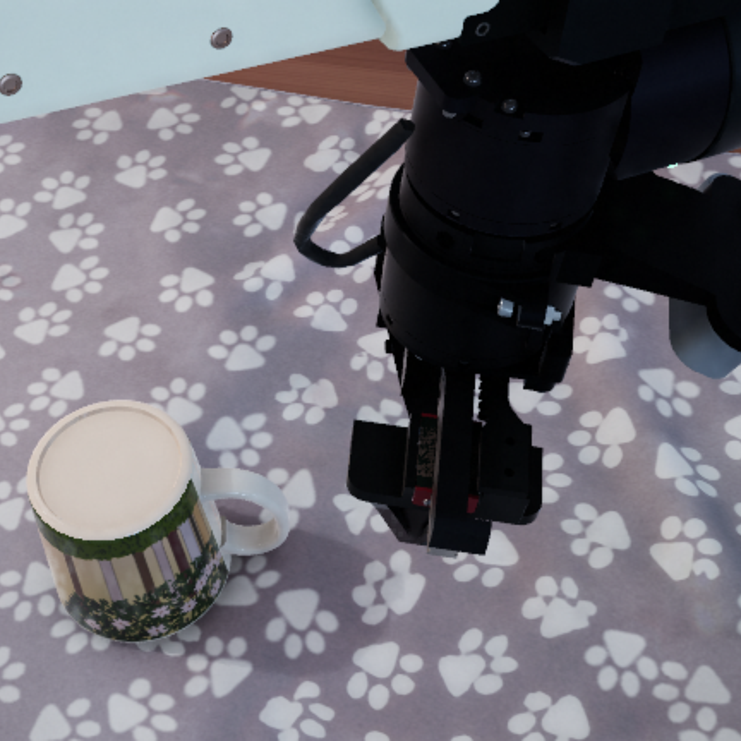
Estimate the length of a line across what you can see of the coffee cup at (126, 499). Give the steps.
Physical size: about 10.5 cm
Edge pixels: (57, 422), (216, 598)
Size in the image = sqrt((216 - 57)^2 + (598 - 422)^2) = 237 px
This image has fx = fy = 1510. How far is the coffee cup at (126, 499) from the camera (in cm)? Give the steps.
Depth = focal length * physical size / size in the image = 1510 * 10.5 / 237 = 66.9 cm
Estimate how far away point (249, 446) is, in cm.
73.0
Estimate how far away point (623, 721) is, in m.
0.61
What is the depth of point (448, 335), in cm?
45.6
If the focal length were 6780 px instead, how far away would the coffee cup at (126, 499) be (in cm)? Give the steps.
Depth = focal length * physical size / size in the image = 6780 * 10.5 / 237 = 300.4 cm
